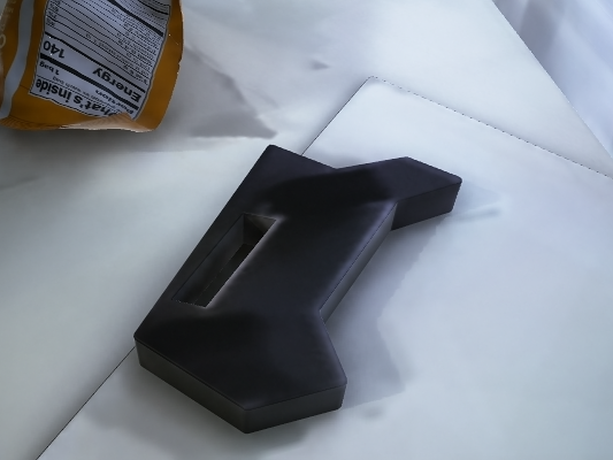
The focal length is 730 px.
Query: does the black plastic bracket @ (284, 308) sit closer to the lens than the surface at (238, 68) does
[a] No [b] Yes
Result: [b] Yes
Query: Report the depth value at the surface at (75, 174).
[a] 20.0 centimetres [b] 34.6 centimetres
Result: [b] 34.6 centimetres
Query: How far does the camera sit from the surface at (6, 196)?
[a] 33.4 centimetres [b] 136.3 centimetres [c] 67.5 centimetres [d] 275.3 centimetres
Result: [a] 33.4 centimetres
Query: I want the depth gap: how far behind the surface at (96, 439) is the surface at (153, 165)?
[a] 9.3 centimetres [b] 20.0 centimetres [c] 92.6 centimetres [d] 43.1 centimetres
Result: [a] 9.3 centimetres
Query: How far away does the surface at (38, 170) sit from the point where this was shot?
[a] 19.6 centimetres [b] 34.5 centimetres
Result: [b] 34.5 centimetres
Query: What depth does the camera see the surface at (96, 312) at?
[a] 29.9 centimetres [b] 48.7 centimetres
Result: [a] 29.9 centimetres
